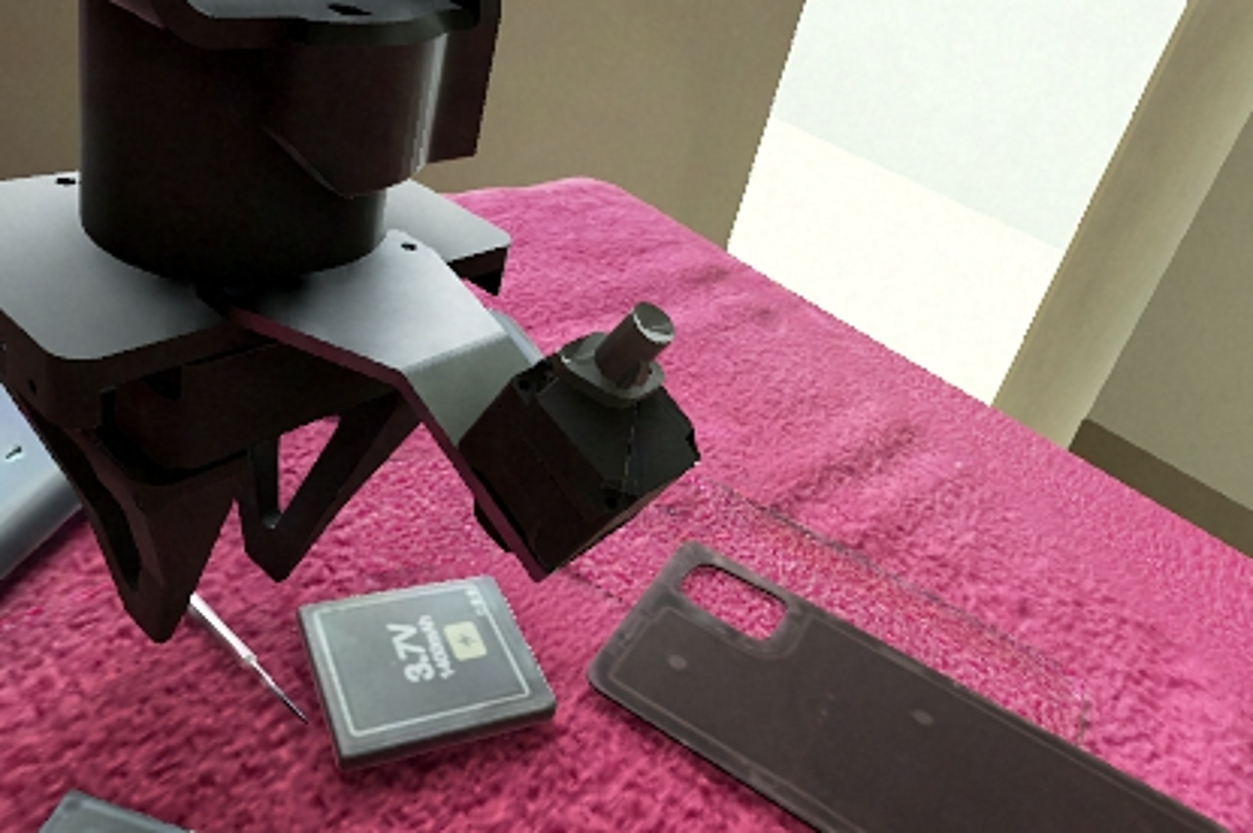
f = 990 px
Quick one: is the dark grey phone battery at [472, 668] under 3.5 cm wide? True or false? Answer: false
